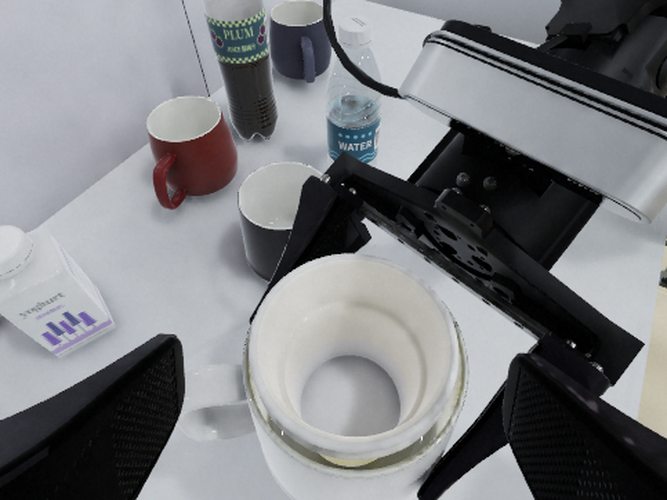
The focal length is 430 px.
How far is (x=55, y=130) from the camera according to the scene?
1.452ft

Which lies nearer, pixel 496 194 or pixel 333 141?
pixel 496 194

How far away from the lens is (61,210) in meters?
0.482

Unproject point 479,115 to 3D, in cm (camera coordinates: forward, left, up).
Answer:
(11.2, -3.9, 3.6)

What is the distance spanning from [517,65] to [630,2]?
10.7 cm

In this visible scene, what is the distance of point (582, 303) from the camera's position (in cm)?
15.6

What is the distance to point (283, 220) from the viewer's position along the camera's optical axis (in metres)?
0.462

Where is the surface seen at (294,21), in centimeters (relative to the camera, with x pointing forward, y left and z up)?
(62.9, 5.8, 34.8)

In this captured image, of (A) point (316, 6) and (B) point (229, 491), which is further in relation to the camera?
(A) point (316, 6)

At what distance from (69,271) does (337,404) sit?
24.8cm

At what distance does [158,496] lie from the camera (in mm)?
320

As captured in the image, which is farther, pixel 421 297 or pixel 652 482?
pixel 421 297

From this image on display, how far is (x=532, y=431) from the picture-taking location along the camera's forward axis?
101 mm

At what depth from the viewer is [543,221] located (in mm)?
159

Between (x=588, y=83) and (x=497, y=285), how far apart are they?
0.296ft

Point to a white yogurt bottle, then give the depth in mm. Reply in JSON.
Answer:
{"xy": [75, 315], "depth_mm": 355}

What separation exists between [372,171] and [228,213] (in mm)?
312

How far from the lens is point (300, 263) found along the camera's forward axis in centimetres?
18.9

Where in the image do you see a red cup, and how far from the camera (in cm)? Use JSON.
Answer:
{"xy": [209, 148], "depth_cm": 44.0}
